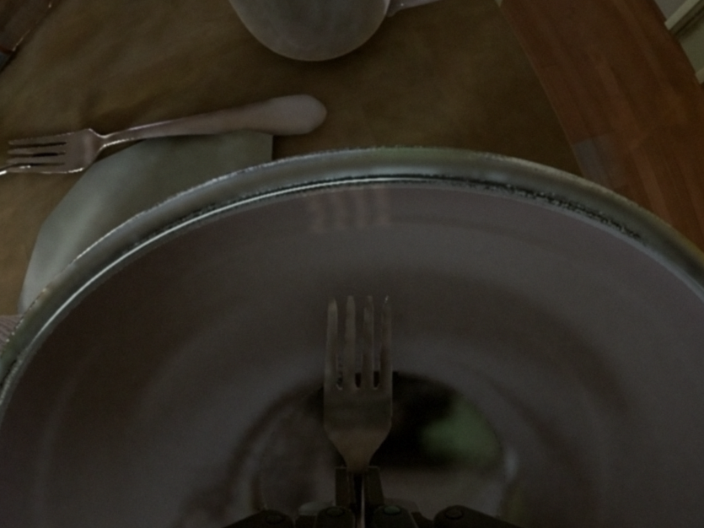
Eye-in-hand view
* **farther from lens, the metal fork located at x=344, y=410 or the spot at x=347, y=69:** spot at x=347, y=69
* **nearer to lens (the spot at x=666, y=42 / the spot at x=389, y=477):** spot at x=389, y=477
* **the spot at x=300, y=164 depth (mm):** 79
